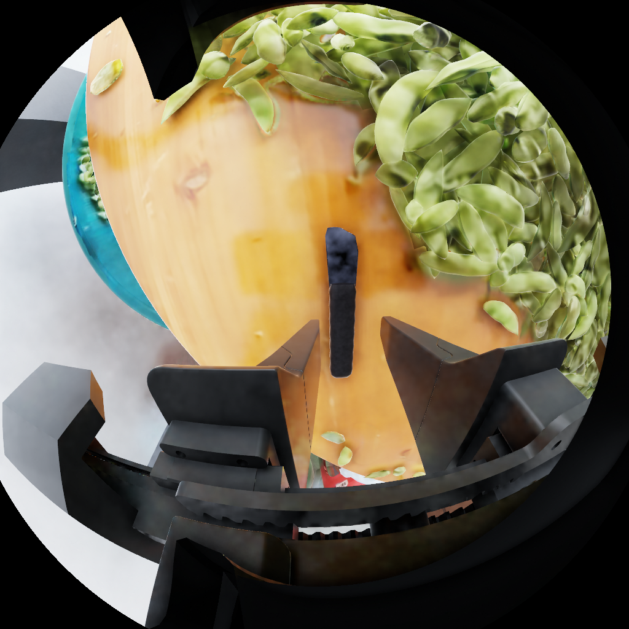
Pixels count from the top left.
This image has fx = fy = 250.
(1) Give me the range from the camera to the loose pod at [499, 313]. I need it in centimetres. Format: JSON
Solution: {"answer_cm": 12.6}
(2) Give me the range from the camera to the spot at pixel [115, 263]. I need it in centimetres. Format: JSON
Solution: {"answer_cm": 19.5}
(3) Give me the range from the camera to the small dark flat bar at [343, 253]. I need it in centimetres. Format: JSON
Solution: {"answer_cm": 11.5}
